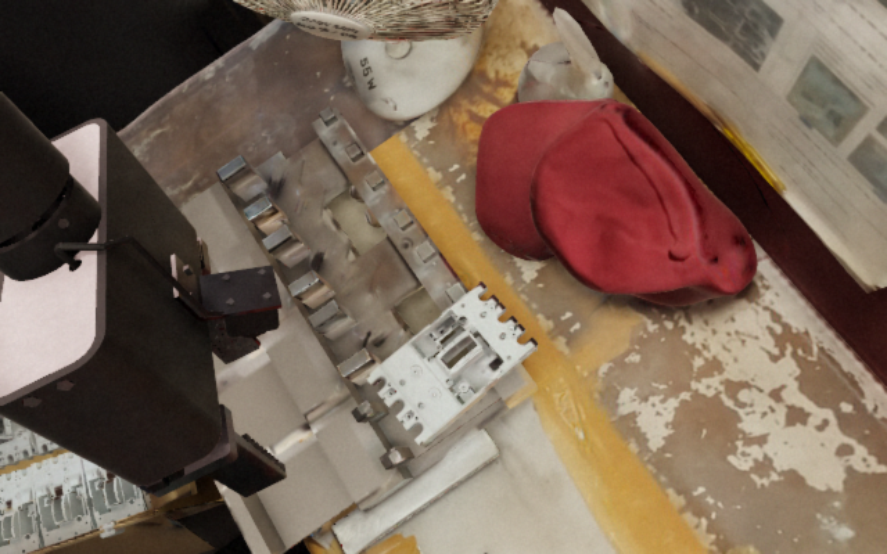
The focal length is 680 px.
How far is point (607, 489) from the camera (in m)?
0.623
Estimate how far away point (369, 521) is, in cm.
62.7
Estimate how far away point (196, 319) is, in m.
0.298
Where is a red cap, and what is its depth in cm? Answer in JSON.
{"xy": [620, 222], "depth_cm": 58.3}
